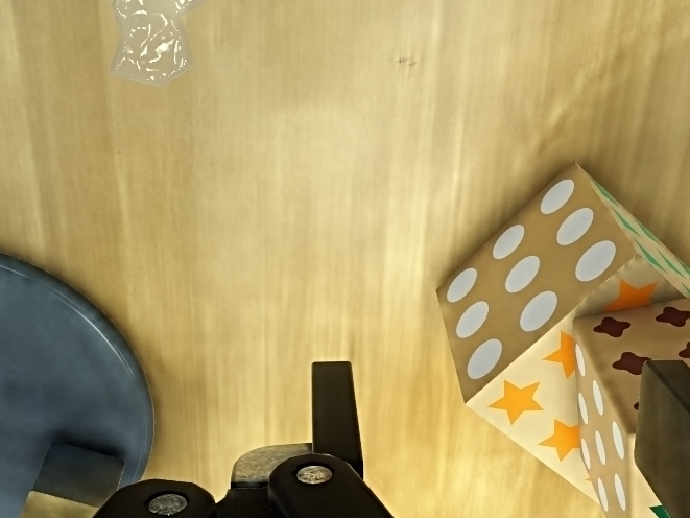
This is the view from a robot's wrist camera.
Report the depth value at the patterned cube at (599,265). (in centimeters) 26.5cm
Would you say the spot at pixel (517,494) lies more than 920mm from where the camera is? no
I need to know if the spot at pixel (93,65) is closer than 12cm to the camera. no
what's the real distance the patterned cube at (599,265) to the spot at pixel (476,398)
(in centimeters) 5.4cm
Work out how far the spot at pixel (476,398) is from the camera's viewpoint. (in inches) 10.9in
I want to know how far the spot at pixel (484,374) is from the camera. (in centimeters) 27.8cm
